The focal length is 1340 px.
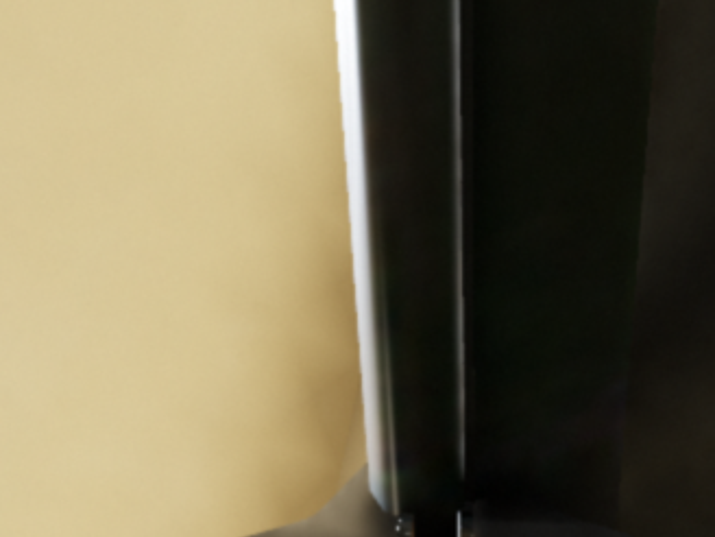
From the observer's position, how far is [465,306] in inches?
3.74

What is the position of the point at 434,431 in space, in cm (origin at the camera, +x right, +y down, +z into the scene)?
(0.6, 1.2, 9.9)

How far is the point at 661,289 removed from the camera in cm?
16.6

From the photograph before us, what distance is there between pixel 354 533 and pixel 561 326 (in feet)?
0.07

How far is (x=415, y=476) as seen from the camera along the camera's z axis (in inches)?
4.00

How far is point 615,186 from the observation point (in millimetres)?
93

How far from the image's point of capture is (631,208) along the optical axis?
9.4cm

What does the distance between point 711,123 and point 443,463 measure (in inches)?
2.72

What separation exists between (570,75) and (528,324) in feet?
0.07

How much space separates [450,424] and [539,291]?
0.039ft

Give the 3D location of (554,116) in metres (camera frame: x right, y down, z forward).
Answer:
(0.013, -0.010, 0.088)

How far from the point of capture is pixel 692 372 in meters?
0.18

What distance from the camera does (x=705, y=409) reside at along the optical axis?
18.1 cm

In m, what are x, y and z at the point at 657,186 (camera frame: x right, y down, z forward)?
(0.035, -0.010, 0.156)

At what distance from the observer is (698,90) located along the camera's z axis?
0.15 metres

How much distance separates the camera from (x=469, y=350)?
0.10 m
